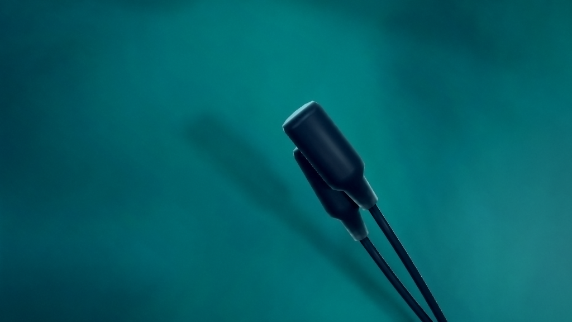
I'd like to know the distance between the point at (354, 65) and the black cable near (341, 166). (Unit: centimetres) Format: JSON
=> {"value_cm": 6.4}
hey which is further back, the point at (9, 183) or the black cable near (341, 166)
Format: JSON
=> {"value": "point at (9, 183)"}
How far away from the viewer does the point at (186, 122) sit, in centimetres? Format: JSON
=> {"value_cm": 21.0}
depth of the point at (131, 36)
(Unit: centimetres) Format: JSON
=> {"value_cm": 21.2}
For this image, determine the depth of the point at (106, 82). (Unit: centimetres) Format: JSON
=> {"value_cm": 21.0}
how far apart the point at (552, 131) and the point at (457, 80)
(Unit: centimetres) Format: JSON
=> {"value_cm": 4.1}
